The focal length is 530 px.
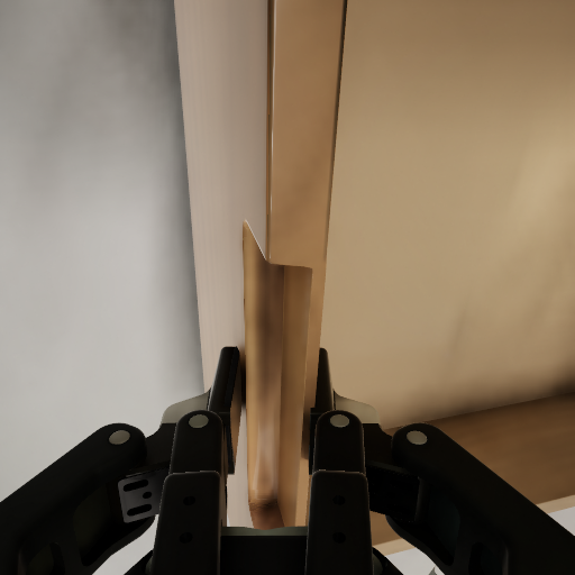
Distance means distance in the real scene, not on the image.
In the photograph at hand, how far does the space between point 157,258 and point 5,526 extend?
202 mm

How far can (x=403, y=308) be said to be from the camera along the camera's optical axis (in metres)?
0.276

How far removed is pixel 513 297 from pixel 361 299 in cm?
9.2

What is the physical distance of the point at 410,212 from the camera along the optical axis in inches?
9.62

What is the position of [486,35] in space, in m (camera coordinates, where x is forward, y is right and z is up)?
(0.208, 0.078, 0.098)

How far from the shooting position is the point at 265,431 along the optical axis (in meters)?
0.179

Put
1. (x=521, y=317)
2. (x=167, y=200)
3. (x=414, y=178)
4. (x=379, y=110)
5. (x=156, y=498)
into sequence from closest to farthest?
(x=156, y=498), (x=379, y=110), (x=414, y=178), (x=167, y=200), (x=521, y=317)

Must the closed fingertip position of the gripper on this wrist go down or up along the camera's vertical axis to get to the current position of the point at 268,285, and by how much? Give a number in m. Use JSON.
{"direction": "up", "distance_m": 0.029}

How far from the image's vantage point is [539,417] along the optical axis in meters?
0.341

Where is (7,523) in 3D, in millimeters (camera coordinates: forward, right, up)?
(106, -55, -47)

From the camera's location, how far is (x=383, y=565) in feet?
0.338

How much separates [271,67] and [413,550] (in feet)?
1.920

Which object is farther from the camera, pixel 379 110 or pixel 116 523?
pixel 379 110

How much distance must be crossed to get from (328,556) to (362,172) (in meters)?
0.165

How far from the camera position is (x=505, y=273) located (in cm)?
28.2

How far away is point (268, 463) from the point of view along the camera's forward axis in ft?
0.617

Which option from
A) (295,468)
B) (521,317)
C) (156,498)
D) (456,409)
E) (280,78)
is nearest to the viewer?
(280,78)

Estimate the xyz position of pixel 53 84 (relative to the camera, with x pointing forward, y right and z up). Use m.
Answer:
(0.236, -0.103, 0.090)

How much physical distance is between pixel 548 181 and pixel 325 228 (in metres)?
0.188

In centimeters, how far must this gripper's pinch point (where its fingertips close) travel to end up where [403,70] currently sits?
12.6

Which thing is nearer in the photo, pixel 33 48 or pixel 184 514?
pixel 184 514

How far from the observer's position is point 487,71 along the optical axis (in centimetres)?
21.6

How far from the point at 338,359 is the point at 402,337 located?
0.037m

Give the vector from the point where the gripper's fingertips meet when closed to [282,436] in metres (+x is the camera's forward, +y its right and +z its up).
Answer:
(-0.005, 0.003, -0.021)

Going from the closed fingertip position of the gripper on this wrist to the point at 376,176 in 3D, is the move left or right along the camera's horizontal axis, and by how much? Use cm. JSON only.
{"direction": "right", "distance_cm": 4.3}

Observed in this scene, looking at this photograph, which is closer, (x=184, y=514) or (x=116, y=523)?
(x=184, y=514)

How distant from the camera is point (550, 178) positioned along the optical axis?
0.836ft
